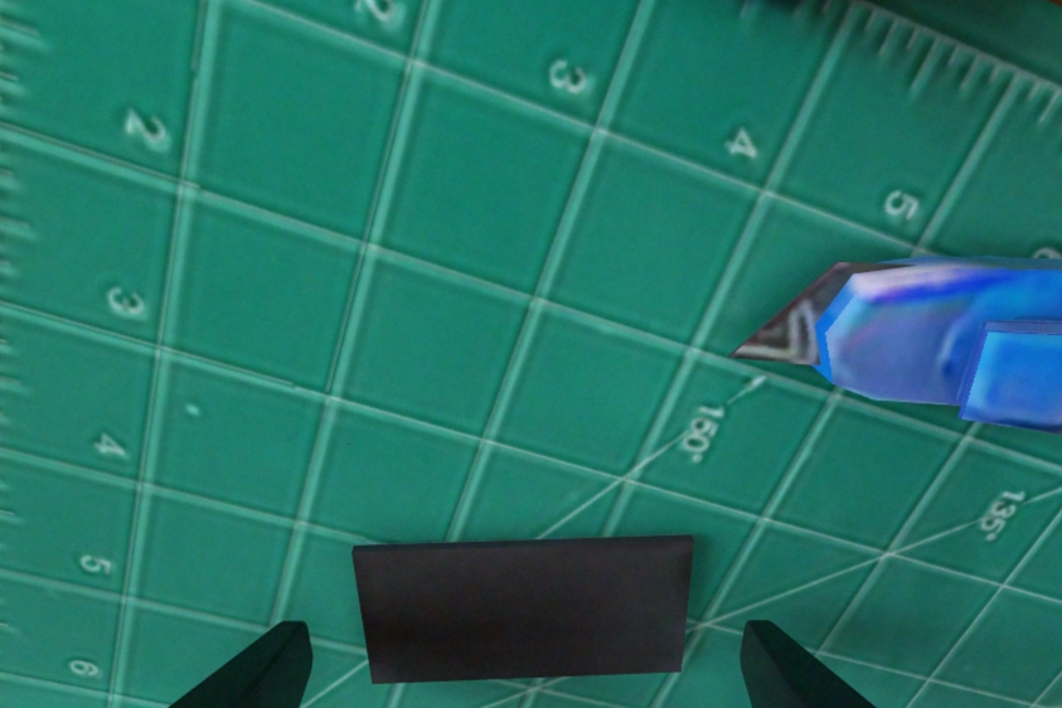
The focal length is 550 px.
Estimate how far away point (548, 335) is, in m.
0.084
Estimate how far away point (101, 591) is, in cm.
9.7
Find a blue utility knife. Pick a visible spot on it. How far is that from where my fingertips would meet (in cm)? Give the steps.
Where the fingertips would meet: at (526, 633), depth ≈ 9.3 cm
Blue utility knife: at (913, 328), depth ≈ 7.3 cm
Forward = object depth - fingertip depth = 7.3 - 9.3 = -2.0 cm
Right of the fingertips ≈ 5.2 cm
Down from the fingertips ≈ -5.3 cm
Total distance = sqrt(forward^2 + right^2 + down^2) = sqrt((-2.0)^2 + 5.2^2 + (-5.3)^2) = 7.7 cm
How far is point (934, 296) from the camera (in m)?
0.071
